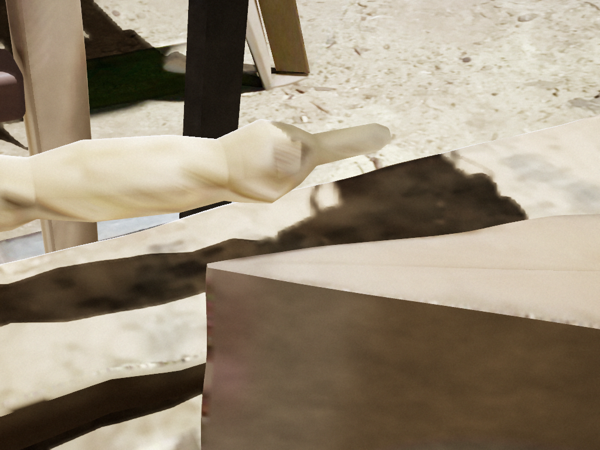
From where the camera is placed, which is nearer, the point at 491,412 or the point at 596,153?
the point at 491,412

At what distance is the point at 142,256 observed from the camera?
1.647ft

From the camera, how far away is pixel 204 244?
0.513m

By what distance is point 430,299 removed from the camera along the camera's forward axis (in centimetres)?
36.7

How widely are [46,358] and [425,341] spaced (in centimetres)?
17.1

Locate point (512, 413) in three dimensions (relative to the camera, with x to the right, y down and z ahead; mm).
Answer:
(83, 74, 397)

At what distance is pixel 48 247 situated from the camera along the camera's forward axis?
88.5cm

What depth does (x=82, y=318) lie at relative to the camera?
46.4 cm

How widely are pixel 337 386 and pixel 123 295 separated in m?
0.132

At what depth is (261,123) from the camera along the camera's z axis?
0.473 metres

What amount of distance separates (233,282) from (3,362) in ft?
0.426

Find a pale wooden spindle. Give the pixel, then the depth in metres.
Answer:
(242, 173), 0.465 metres

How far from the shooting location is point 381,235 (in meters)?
0.533

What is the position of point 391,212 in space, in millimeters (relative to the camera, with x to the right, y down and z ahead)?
(50, -7, 550)

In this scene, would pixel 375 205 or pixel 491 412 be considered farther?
pixel 375 205

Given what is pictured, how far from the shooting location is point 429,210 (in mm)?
555

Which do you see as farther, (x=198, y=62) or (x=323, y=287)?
(x=198, y=62)

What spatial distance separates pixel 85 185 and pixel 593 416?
0.231 m
